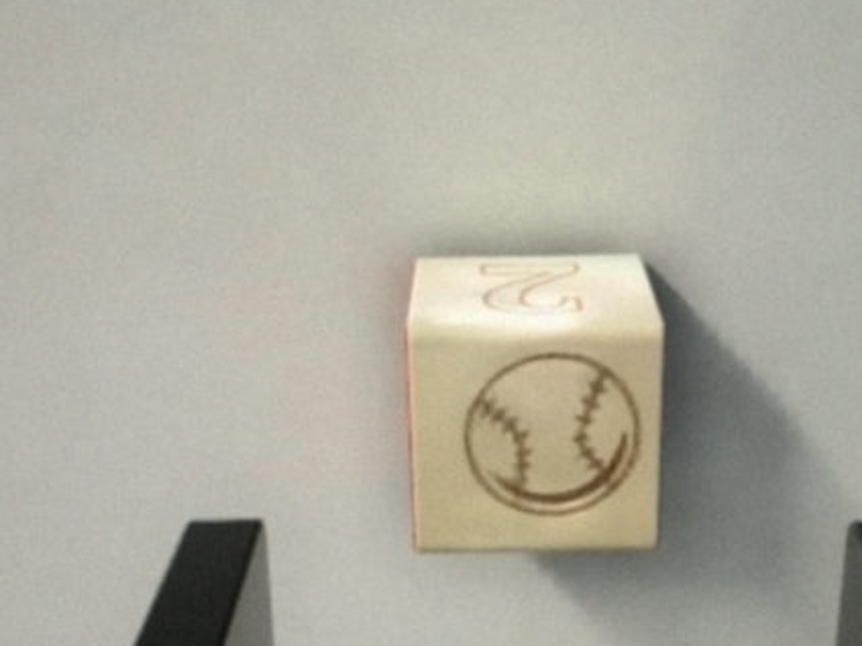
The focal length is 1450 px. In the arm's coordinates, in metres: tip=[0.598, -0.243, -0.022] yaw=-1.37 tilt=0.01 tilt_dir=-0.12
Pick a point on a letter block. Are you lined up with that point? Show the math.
Letter block: at (559, 375)
Where the gripper would land: (541, 453)
Error right in the image ≈ 0.002 m
Error up in the image ≈ 0.010 m
Image right, in the arm's axes = (cos(yaw), sin(yaw)) = (cos(-1.37), sin(-1.37)) = (0.199, -0.980)
Image up, in the arm's axes = (-sin(yaw), cos(yaw)) = (0.980, 0.199)
Move = error right × image right + error up × image up = 0.002 × (0.199, -0.980) + 0.010 × (0.980, 0.199) = (0.010, 0.000) m
Goal = tip + move = (0.598, -0.243) + (0.010, 0.000) = (0.608, -0.243) m
Length of the move = √(0.010² + 0.000²) = 0.010 m
Lined up (within 0.02 m)? 0.010 < 0.02, so yes
